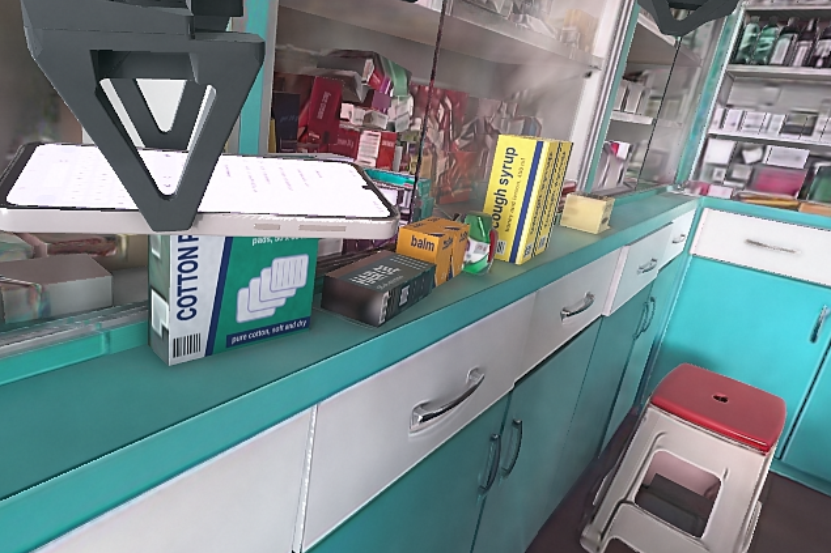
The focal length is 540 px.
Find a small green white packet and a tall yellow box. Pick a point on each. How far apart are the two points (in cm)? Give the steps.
Small green white packet: at (478, 245), depth ~ 67.4 cm
Tall yellow box: at (529, 171), depth ~ 72.8 cm
Gap across the image ~ 13.2 cm
Depth gap = 72.8 - 67.4 = 5.4 cm
Distance = sqrt(gap across the image**2 + depth gap**2) = sqrt(13.2**2 + 5.4**2) = 14.3 cm
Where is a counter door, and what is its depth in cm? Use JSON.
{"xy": [627, 317], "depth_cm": 146.4}
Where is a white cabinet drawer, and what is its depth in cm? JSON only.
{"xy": [372, 437], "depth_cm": 54.4}
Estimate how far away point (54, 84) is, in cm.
15.9
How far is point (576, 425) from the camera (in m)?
1.40
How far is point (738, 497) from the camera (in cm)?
123.5
